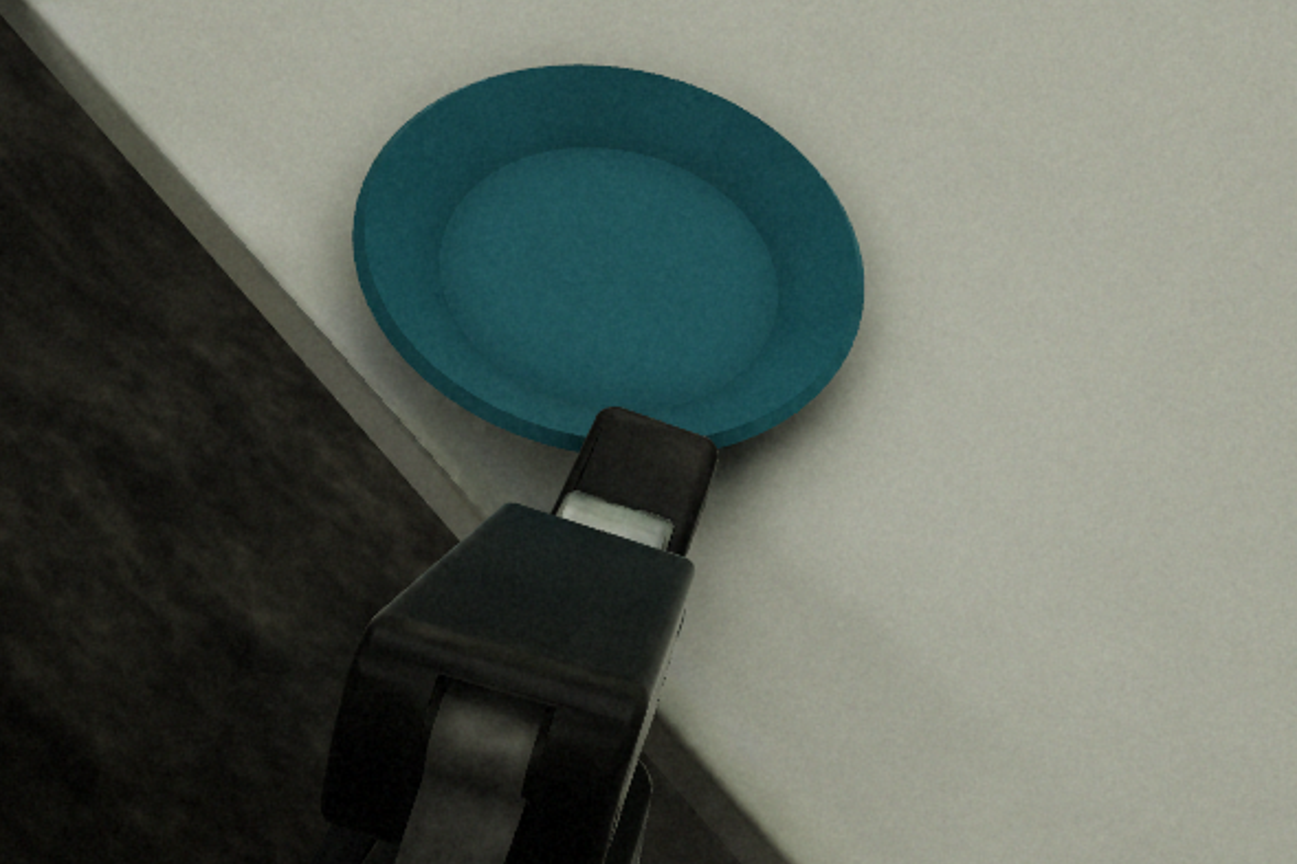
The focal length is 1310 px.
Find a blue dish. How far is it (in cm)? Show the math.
Location: (493, 289)
Opposite edges: (356, 265), (859, 249)
Apparent span = √((859 − 356)² + (265 − 249)²) = 503 px
Physical span ≈ 9.6 cm
Depth = focal length × physical span ÷ apparent span = 1310 × 9.6 ÷ 503 = 25.0 cm
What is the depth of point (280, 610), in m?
1.00
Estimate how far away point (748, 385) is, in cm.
24.5
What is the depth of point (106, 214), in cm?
116.3
